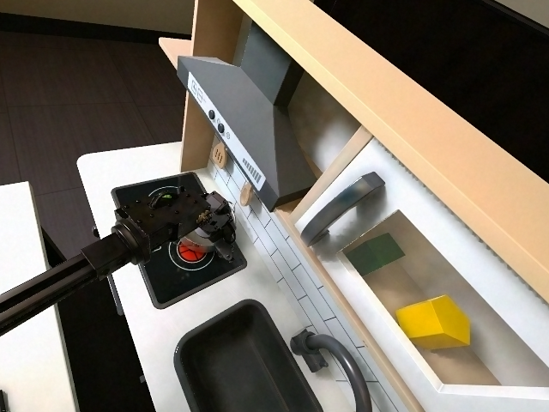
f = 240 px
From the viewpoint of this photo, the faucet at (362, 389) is 12 inches away.
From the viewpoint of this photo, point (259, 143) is 10 inches away.
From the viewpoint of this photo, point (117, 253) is 8 inches away.
